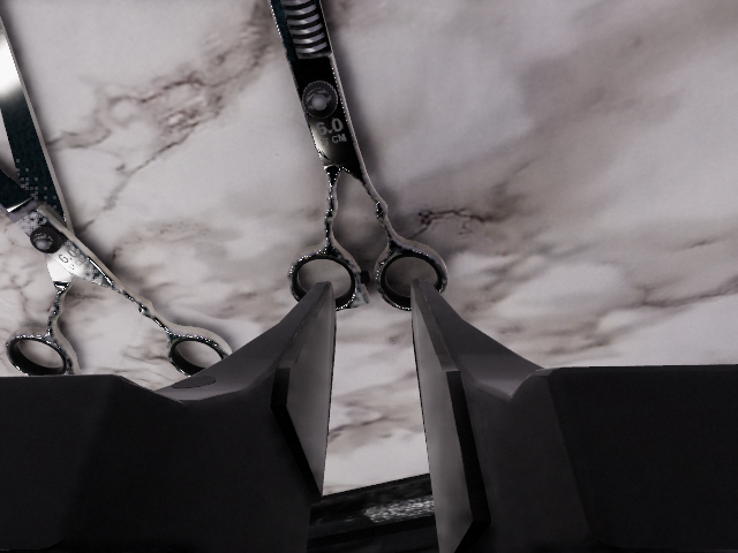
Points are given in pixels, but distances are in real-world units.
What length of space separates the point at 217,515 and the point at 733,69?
159 mm

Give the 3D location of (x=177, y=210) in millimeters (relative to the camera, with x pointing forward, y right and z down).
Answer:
(159, -63, -22)

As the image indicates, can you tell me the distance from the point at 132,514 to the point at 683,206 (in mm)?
170

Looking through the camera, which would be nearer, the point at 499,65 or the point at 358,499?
the point at 499,65

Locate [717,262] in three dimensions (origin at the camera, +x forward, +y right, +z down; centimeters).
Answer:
(16.8, 11.7, -0.5)

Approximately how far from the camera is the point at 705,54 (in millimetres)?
130

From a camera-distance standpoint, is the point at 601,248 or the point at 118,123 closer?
the point at 118,123

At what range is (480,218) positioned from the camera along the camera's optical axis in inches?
6.27

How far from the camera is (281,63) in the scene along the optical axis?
0.432 ft

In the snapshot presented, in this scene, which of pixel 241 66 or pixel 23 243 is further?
pixel 23 243

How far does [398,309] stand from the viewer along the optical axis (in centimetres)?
18.3

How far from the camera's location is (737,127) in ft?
0.462

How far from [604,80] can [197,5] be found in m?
0.109

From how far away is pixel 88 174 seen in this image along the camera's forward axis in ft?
0.497

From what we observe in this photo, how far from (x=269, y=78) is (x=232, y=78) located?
0.010 meters

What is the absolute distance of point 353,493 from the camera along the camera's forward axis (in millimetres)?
285

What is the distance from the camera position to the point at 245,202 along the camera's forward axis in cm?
15.7

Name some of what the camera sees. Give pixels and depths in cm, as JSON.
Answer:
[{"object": "silver scissors", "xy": [40, 216], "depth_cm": 15.3}]
